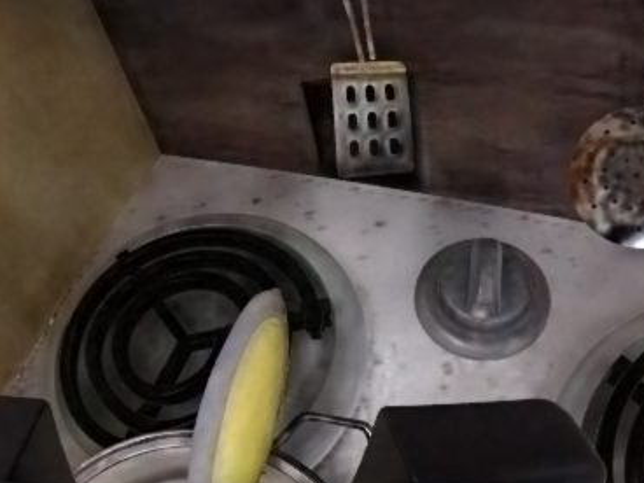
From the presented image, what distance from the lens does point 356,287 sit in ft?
0.766

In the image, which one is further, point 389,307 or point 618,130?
point 389,307

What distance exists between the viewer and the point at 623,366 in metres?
0.177

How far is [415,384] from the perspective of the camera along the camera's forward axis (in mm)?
203

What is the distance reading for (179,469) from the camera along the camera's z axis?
6.75 inches

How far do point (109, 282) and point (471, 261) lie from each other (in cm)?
14.6

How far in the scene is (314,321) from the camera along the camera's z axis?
20.4 centimetres

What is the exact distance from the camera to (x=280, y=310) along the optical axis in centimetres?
16.8

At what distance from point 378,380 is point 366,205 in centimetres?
8.5

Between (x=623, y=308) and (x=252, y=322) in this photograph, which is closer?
(x=252, y=322)

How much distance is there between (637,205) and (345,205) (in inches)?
4.98

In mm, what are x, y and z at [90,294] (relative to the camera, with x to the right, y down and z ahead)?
(-95, 22, 226)

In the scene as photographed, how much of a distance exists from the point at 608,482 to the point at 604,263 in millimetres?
98

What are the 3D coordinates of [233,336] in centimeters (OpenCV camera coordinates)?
(-2.5, 2.7, 16.3)

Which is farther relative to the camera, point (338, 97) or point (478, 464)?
point (338, 97)

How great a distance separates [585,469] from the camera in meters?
0.045

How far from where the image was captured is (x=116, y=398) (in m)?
0.194
